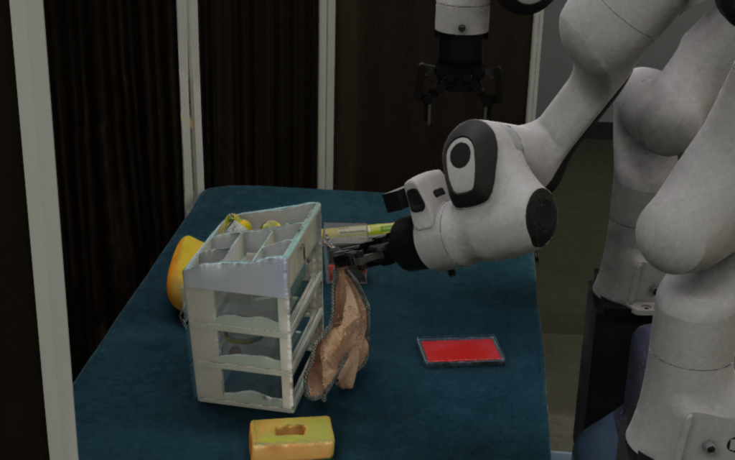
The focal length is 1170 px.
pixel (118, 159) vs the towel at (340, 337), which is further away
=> Pixel (118, 159).
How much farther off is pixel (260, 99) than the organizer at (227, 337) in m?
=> 1.05 m.
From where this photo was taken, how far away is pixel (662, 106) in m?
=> 1.83 m.
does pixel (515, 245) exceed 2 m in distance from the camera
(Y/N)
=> N.
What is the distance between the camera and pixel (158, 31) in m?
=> 2.40 m.
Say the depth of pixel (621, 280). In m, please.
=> 2.01 m.
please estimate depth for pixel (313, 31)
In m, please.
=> 2.83 m.
